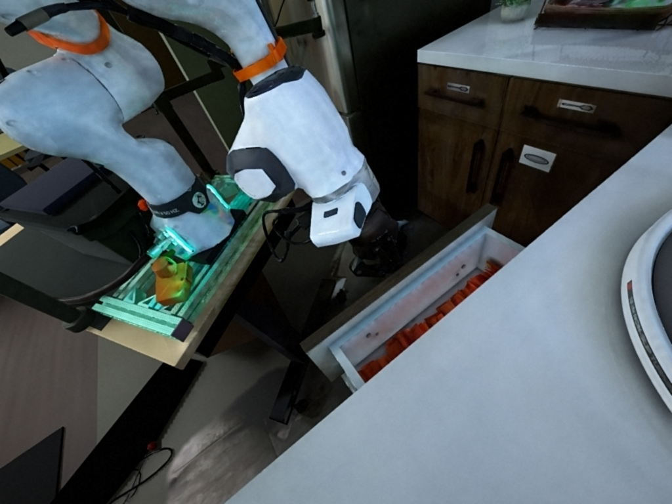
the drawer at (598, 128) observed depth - 64.6 cm
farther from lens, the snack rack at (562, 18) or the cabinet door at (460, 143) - The cabinet door
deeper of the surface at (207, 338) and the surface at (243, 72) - The surface at (207, 338)
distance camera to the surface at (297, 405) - 103.2 cm
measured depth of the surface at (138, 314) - 60.9 cm
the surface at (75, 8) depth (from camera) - 24.9 cm
